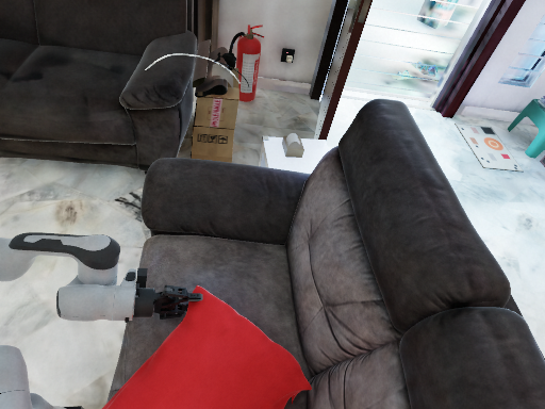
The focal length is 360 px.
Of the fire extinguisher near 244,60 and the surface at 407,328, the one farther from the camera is the fire extinguisher near 244,60.
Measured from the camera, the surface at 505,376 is 0.56 metres away.
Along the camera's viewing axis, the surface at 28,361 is 1.30 metres out.
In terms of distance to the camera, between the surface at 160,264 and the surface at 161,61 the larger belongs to the surface at 161,61.
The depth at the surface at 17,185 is 1.82 metres.
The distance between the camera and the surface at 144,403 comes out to 0.75 metres.
